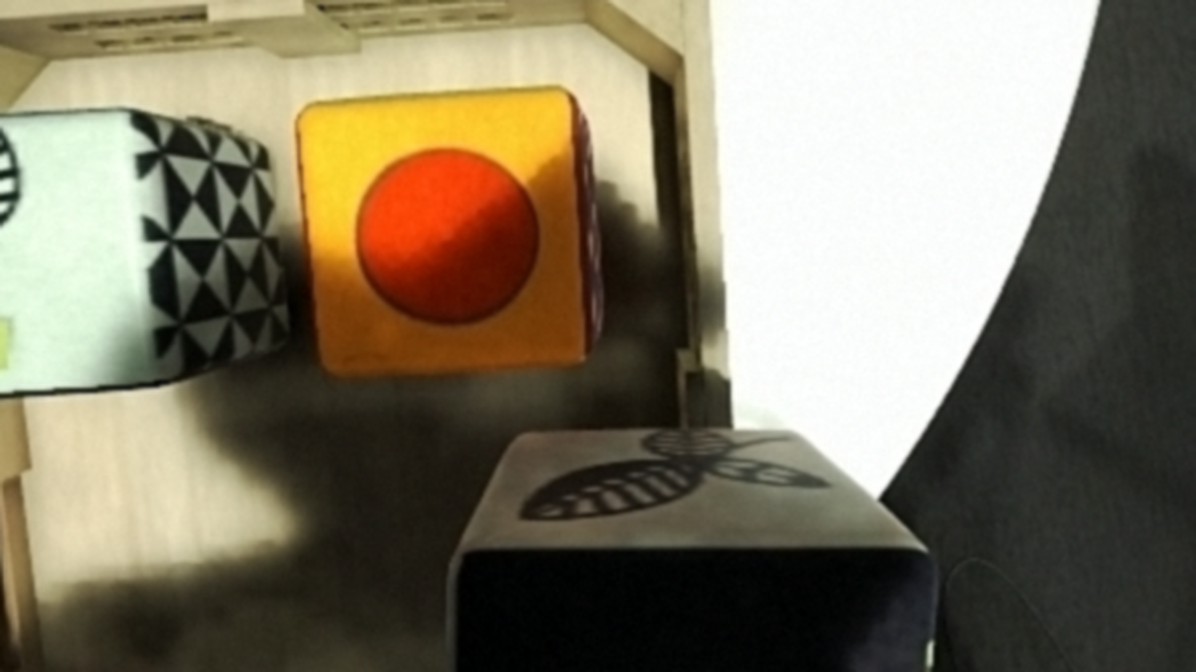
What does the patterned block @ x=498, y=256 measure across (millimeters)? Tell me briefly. The patterned block @ x=498, y=256: about 81 millimeters.
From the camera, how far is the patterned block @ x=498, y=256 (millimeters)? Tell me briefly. About 201 millimeters from the camera.
